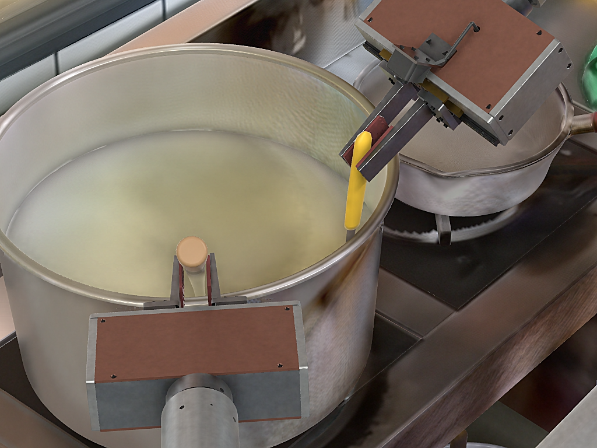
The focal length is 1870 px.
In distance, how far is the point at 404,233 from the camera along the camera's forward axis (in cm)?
187.3

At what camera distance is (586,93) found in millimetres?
2058

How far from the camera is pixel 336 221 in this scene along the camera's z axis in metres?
1.68

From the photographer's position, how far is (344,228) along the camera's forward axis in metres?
1.67

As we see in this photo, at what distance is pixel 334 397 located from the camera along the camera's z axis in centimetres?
162.8

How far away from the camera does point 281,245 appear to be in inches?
64.94

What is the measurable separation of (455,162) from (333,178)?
9.57 inches

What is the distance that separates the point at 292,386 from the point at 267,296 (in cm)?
20.2

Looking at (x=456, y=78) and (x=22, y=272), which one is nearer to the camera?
(x=456, y=78)

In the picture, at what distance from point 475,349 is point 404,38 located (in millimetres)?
391

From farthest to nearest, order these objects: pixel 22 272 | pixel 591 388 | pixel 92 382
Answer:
pixel 591 388 → pixel 22 272 → pixel 92 382

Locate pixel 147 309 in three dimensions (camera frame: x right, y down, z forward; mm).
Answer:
(-109, 62, 1351)

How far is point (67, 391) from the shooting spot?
1.59m

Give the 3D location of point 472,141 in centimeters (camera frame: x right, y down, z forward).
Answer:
(18.2, -8.6, 195.6)

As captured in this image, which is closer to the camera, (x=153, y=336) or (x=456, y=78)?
(x=153, y=336)

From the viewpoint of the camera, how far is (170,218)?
167.6 cm

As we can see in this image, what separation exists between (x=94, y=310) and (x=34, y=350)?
13.0 cm

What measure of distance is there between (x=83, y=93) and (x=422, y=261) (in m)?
0.38

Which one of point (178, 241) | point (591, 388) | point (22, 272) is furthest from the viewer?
point (591, 388)

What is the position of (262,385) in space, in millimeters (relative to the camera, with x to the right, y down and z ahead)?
(-25, 111, 1285)

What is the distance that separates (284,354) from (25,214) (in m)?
0.46

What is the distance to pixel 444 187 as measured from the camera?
1817 millimetres

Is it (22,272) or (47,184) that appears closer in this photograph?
(22,272)
